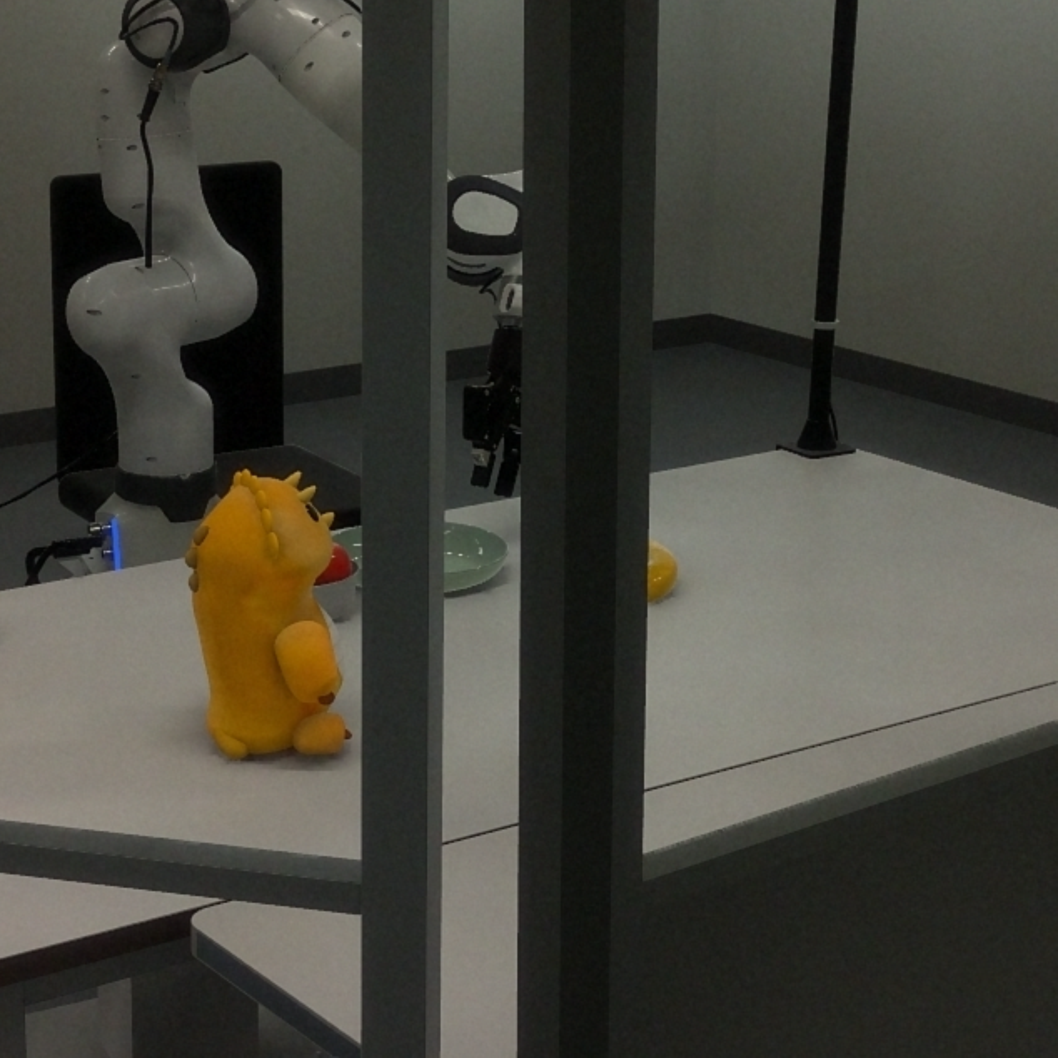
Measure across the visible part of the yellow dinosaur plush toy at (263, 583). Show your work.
True size ~ 23.7 cm
Endpoints: (254, 475), (277, 750)
Size in the image = sqrt((277 - 254)**2 + (750 - 475)**2) = 276 px
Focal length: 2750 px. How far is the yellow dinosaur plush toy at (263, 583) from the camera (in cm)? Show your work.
Depth = focal length * true size / size in the image = 2750 * 23.7 / 276 = 236.1 cm
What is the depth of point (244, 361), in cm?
451.5
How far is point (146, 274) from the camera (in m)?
3.091
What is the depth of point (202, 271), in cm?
313.9
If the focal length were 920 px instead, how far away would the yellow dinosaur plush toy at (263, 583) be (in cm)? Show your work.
Depth = focal length * true size / size in the image = 920 * 23.7 / 276 = 79.0 cm
